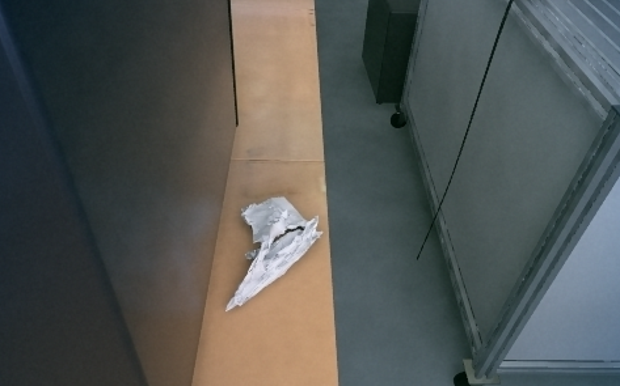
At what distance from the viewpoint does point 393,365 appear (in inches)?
48.81

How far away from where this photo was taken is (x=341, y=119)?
2107 mm

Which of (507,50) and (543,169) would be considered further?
(507,50)

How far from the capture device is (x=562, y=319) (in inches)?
39.51

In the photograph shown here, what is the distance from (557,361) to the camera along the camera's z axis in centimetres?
111.7

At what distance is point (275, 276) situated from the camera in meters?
0.49

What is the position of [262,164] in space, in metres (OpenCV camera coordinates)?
(-0.062, -0.038, 0.634)

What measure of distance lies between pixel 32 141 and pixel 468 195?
47.67 inches

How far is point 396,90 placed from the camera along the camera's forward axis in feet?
7.03

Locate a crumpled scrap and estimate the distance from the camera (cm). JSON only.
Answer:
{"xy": [262, 266], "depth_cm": 47.5}

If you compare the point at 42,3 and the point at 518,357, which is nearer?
the point at 42,3

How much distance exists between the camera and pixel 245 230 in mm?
542

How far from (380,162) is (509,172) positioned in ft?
2.87

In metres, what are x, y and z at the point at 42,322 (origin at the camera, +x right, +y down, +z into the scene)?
(-0.125, 0.061, 0.225)

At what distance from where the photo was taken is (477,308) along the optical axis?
1.18 metres

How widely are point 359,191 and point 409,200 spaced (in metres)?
0.18

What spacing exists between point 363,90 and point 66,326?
218.2 centimetres

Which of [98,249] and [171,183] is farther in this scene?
[171,183]
